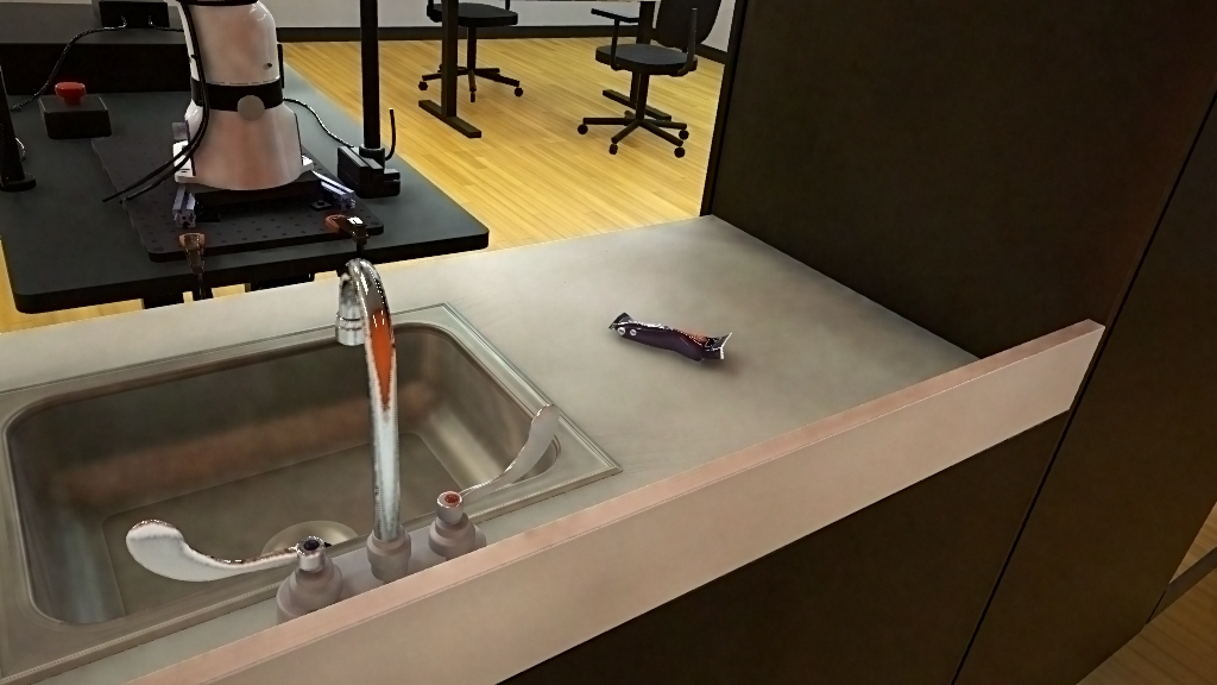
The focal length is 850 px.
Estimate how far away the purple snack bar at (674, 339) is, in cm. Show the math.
True span ≈ 13.4 cm
Opposite edges: (608, 327), (722, 348)
Span in pixels = √((722 − 608)² + (348 − 327)²) = 116 px
Depth = focal length × true span / span in pixels = 850 × 13.4 / 116 = 98.2 cm
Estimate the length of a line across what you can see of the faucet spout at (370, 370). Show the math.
True span ≈ 19.1 cm
Opposite edges: (352, 259), (398, 536)
Span in pixels = √((398 − 352)² + (536 − 259)²) = 281 px
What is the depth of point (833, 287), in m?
1.178
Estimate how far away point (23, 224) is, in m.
1.096
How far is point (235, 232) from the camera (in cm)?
112.9
